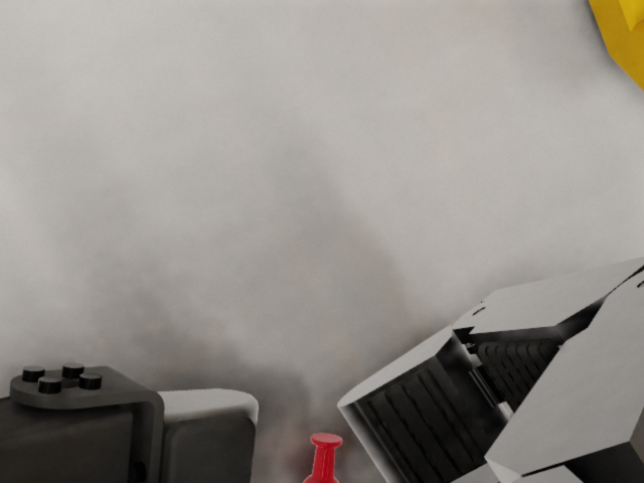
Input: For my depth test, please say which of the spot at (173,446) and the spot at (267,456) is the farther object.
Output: The spot at (267,456)
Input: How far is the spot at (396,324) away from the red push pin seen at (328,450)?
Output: 3cm
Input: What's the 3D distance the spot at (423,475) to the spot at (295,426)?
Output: 5cm
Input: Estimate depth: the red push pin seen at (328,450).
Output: 21cm
